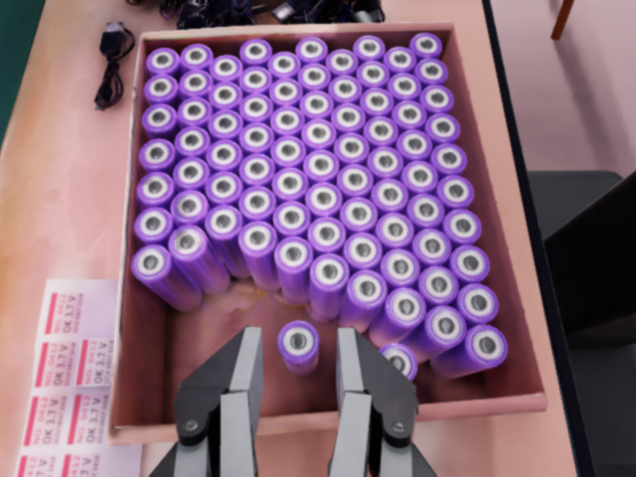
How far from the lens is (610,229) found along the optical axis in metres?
0.541

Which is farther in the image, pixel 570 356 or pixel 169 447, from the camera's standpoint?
pixel 570 356

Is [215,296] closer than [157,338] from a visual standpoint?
No

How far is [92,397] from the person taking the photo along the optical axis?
24.5cm

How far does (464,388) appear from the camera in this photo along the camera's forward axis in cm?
24.9

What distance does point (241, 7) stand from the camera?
0.309 metres

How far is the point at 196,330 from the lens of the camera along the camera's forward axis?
0.848 feet

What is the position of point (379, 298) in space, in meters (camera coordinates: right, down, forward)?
(0.027, 0.027, 0.200)

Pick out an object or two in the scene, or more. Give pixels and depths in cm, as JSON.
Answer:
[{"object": "purple battery", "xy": [302, 350], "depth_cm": 19.2}]

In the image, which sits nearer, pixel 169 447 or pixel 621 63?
pixel 169 447

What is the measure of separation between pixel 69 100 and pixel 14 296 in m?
0.141

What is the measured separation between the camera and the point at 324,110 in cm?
23.7

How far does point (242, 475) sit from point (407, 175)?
6.19 inches

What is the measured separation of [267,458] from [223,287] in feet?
0.309

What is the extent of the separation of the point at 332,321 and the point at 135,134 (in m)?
0.147

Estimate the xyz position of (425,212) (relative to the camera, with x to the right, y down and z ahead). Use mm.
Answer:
(51, -12, 216)

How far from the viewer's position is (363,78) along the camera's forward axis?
9.67 inches

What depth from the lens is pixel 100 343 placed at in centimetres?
25.5
